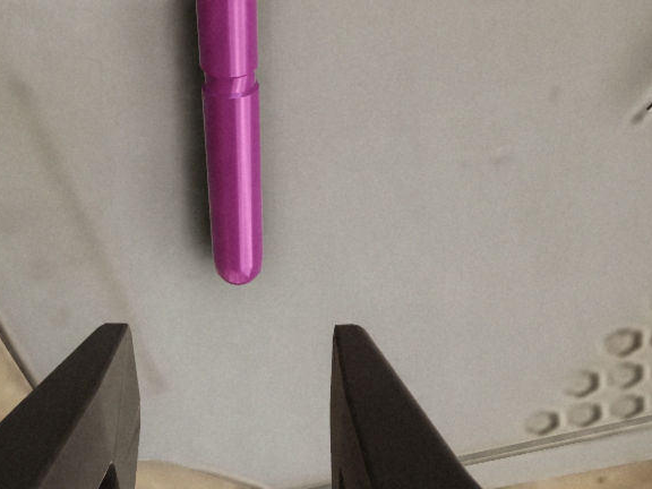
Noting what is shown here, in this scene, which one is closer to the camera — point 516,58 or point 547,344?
point 516,58

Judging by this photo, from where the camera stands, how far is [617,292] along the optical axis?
0.485 ft

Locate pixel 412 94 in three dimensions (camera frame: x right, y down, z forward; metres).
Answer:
(0.012, -0.021, 0.125)

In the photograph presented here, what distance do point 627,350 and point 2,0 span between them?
11.2 cm

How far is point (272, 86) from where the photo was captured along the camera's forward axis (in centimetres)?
12.3

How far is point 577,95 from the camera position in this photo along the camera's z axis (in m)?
0.13

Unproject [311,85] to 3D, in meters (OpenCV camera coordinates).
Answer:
(-0.002, -0.022, 0.124)

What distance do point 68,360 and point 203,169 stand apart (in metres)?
0.05

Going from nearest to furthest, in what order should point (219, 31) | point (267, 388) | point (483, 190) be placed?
point (219, 31) < point (483, 190) < point (267, 388)

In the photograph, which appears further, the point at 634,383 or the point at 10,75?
the point at 634,383

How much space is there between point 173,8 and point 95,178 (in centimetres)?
2.9

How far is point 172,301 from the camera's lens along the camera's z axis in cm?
14.5

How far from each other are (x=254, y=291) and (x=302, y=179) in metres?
0.02

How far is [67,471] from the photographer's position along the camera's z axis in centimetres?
7.0

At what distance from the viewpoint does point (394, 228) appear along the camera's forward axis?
0.14 meters

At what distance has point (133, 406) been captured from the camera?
0.321 feet

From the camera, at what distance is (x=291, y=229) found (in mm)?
138

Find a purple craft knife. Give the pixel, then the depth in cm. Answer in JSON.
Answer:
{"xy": [240, 230], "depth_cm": 12.8}
